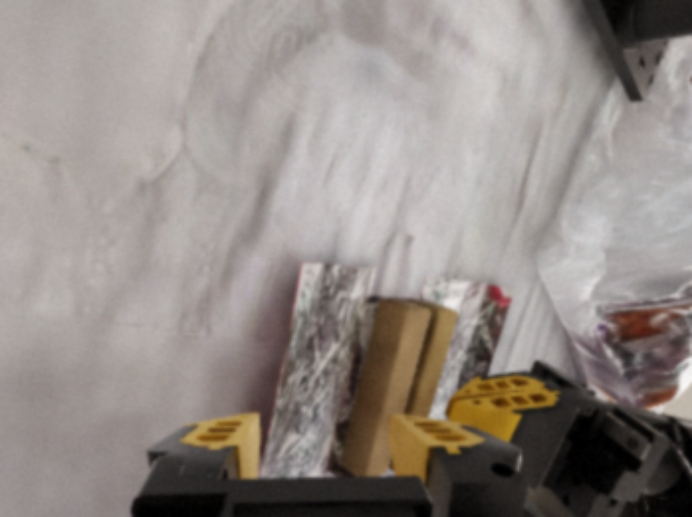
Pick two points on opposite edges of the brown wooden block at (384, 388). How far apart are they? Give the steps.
True size ≈ 3.2 cm
Endpoints: (359, 382), (408, 395)
Size in the image = √((408 - 359)² + (395 - 382)²) = 51 px
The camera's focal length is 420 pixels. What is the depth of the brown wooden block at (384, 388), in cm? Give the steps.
Depth = focal length × true size / size in the image = 420 × 3.2 / 51 = 26.4 cm
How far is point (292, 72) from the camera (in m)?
0.183
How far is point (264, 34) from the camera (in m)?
0.170
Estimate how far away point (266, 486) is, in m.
0.100
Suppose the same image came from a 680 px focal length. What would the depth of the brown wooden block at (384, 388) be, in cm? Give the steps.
Depth = focal length × true size / size in the image = 680 × 3.2 / 51 = 42.7 cm
